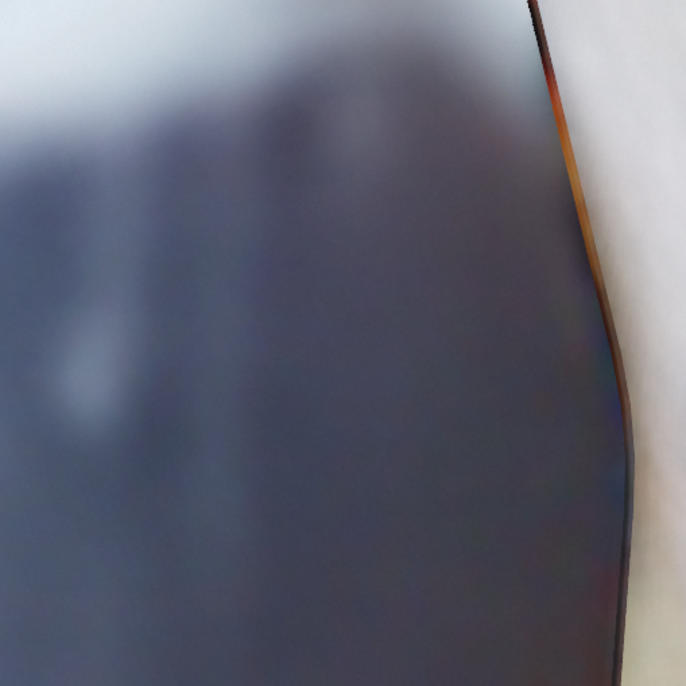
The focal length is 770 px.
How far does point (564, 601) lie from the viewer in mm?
67

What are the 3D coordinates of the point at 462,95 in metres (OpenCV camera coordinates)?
(0.011, -0.022, 0.068)

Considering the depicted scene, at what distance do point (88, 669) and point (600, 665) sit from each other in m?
0.04

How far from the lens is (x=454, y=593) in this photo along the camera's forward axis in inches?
2.62

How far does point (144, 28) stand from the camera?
0.07m

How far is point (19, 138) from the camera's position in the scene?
0.216 feet

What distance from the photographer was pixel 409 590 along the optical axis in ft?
0.22

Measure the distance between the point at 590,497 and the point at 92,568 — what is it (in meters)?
0.04

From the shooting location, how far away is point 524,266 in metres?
0.07

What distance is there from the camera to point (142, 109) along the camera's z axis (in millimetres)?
66

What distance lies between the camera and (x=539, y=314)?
0.07 meters

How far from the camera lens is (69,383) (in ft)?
0.21

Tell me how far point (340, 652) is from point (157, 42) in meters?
0.06

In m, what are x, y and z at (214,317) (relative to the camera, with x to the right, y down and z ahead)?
(-0.011, -0.002, 0.066)

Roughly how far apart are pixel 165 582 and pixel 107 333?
0.072 feet

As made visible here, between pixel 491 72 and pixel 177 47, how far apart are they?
28mm

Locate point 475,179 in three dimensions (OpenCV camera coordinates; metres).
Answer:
(0.012, -0.014, 0.068)
